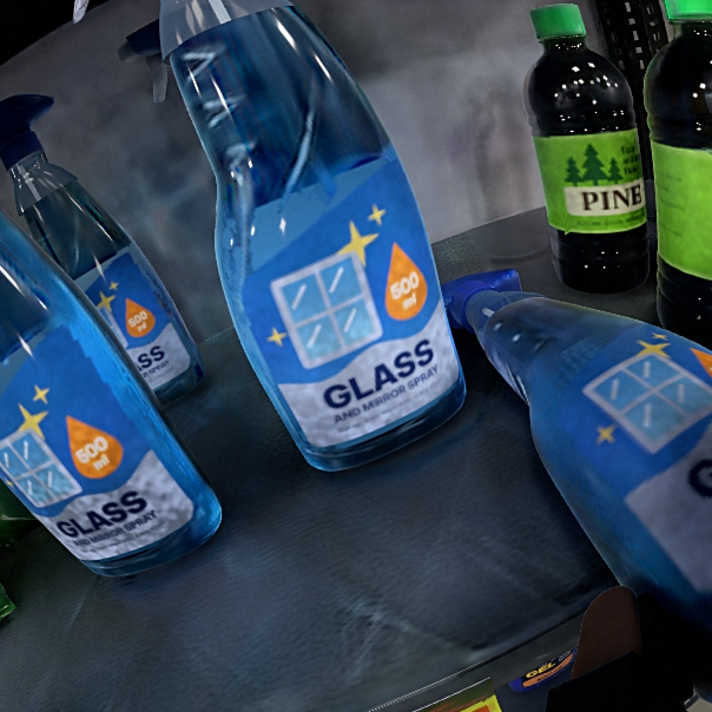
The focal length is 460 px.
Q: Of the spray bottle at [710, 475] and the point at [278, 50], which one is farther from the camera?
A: point at [278, 50]
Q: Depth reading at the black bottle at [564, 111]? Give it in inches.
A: 8.7
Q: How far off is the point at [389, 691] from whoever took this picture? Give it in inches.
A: 4.5
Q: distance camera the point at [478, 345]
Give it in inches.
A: 10.6
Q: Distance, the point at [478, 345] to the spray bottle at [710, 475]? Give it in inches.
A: 7.3
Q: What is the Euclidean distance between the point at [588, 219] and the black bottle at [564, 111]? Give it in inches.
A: 2.7
